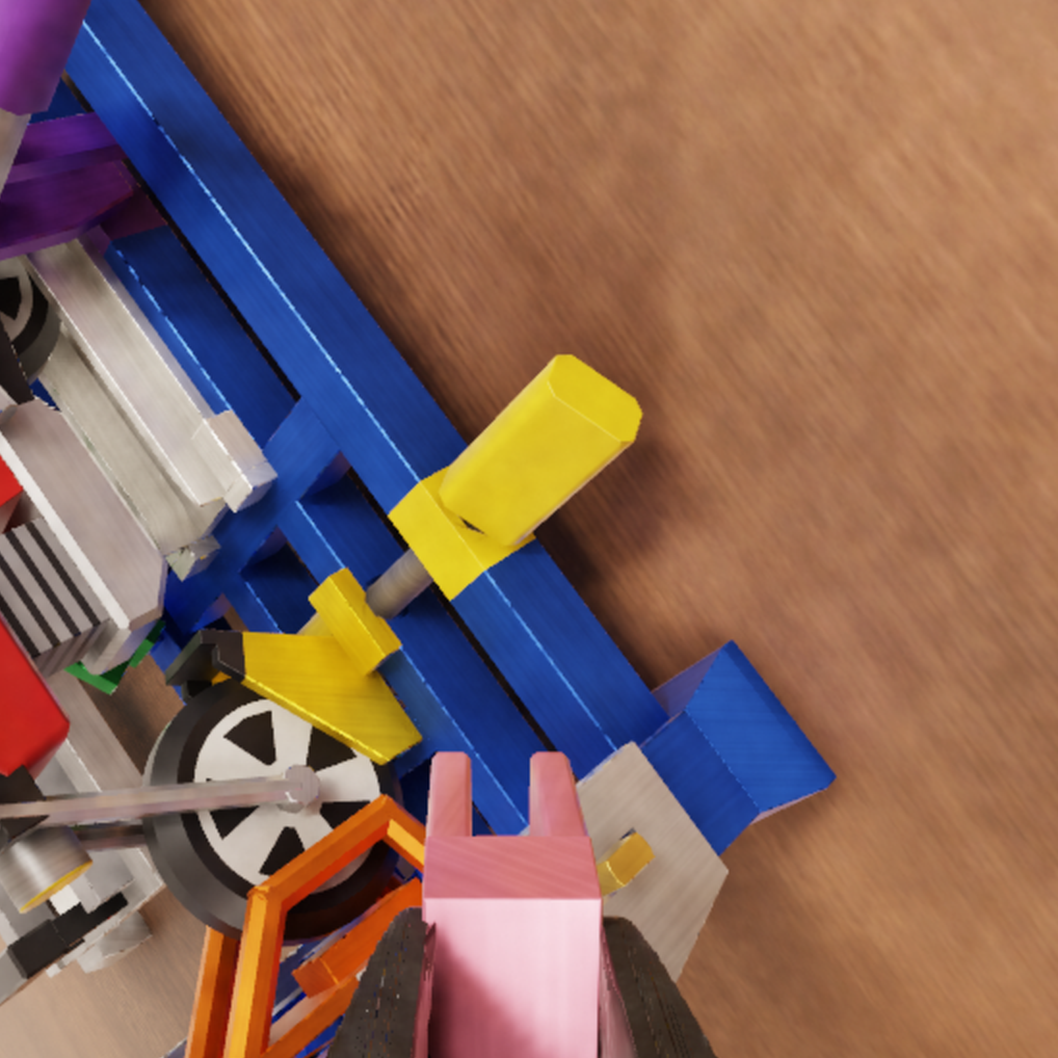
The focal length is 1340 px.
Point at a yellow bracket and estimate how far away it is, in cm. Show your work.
Location: (315, 667)
Opposite edges: (193, 639), (400, 705)
Size in pixels = √((400 - 193)² + (705 - 639)²) = 217 px
True size ≈ 4.1 cm
Distance from the camera = focal length × true size / size in pixels = 1340 × 4.1 / 217 = 25.3 cm
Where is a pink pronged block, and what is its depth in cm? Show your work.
Location: (548, 943)
Opposite edges: (422, 916), (603, 916)
Size in pixels = 603 - 422 = 181 px
True size ≈ 1.5 cm
Distance from the camera = focal length × true size / size in pixels = 1340 × 1.5 / 181 = 11.1 cm
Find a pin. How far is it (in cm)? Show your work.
Location: (592, 428)
Opposite edges: (501, 413), (577, 490)
Size in pixels = √((577 - 501)² + (490 - 413)²) = 108 px
True size ≈ 1.7 cm
Distance from the camera = focal length × true size / size in pixels = 1340 × 1.7 / 108 = 21.1 cm
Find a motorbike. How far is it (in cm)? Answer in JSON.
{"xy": [52, 582], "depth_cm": 22.9}
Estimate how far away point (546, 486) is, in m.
0.207
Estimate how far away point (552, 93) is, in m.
0.211
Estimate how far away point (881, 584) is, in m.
0.204
